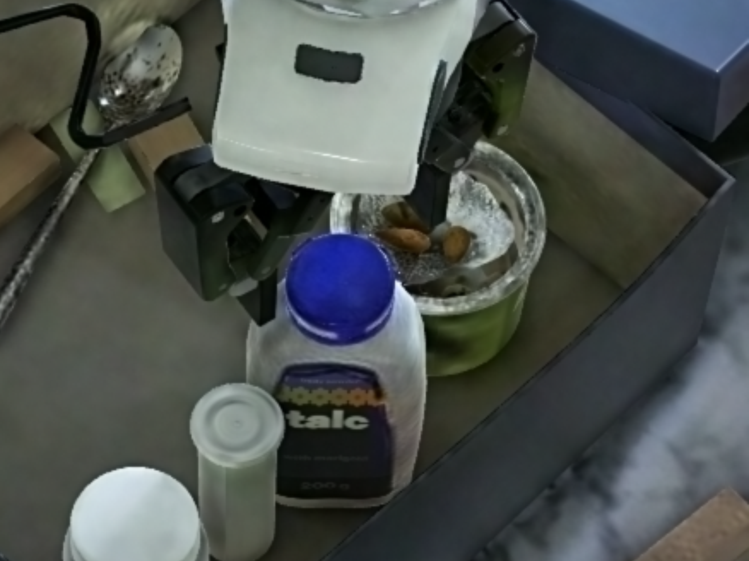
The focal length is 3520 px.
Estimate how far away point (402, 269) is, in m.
1.398
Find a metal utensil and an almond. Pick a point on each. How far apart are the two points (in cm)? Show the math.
Metal utensil: pixel (142, 64), depth ≈ 150.1 cm
Almond: pixel (406, 236), depth ≈ 139.2 cm
Offset in the image plane ≈ 13.0 cm
Depth offset = 150.1 - 139.2 = 10.9 cm
Distance = sqrt(offset in the image plane^2 + depth offset^2) = sqrt(13.0^2 + 10.9^2) = 17.0 cm
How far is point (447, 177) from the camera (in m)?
1.260
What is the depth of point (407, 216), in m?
1.400
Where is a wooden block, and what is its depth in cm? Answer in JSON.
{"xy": [9, 165], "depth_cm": 145.6}
